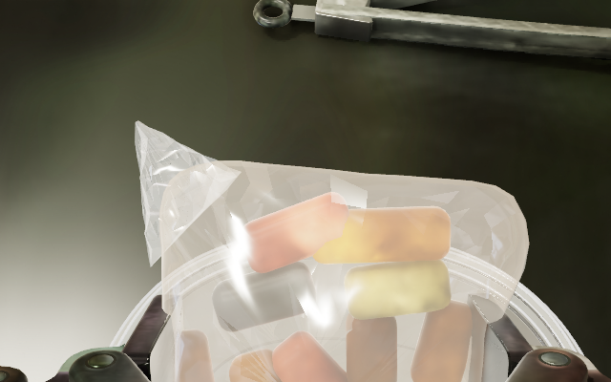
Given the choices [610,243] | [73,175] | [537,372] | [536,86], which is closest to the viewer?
[537,372]

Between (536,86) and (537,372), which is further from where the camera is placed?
(536,86)

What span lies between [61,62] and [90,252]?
0.417 feet

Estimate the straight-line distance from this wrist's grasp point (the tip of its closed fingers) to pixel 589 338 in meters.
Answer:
0.178

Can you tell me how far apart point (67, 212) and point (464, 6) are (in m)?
0.257

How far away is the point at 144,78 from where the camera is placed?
392 mm

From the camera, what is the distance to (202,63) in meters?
0.396

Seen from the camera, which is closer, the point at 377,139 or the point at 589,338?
the point at 589,338

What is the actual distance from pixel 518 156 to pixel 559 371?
24.8 cm

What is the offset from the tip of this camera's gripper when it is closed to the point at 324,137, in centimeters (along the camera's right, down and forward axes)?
(0.6, -6.2, 18.4)

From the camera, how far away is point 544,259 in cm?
32.9

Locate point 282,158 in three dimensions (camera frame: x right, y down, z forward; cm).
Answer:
(-1.2, -1.7, 36.2)

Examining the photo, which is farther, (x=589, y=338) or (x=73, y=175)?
(x=73, y=175)

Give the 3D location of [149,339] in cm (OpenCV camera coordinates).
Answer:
(-3.3, 3.1, 14.6)

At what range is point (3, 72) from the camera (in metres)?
0.396

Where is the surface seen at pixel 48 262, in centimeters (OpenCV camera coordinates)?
(-12.5, 3.4, 33.4)

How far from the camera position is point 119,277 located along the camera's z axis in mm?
329

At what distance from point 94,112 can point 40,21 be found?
81 millimetres

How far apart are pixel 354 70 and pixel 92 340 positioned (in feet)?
0.659

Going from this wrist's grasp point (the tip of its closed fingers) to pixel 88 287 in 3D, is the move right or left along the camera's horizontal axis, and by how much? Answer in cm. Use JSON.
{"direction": "left", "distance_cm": 10.7}

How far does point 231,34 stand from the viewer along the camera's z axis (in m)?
0.407

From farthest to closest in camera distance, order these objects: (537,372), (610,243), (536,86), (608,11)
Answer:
(608,11), (536,86), (610,243), (537,372)

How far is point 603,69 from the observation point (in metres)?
0.388

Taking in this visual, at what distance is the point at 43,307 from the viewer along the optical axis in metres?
0.322

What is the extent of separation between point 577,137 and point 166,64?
0.230 metres

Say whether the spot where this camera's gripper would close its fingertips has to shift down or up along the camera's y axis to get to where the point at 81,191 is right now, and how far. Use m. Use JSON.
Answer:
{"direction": "up", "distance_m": 0.033}

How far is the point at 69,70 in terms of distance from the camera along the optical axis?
1.299 ft
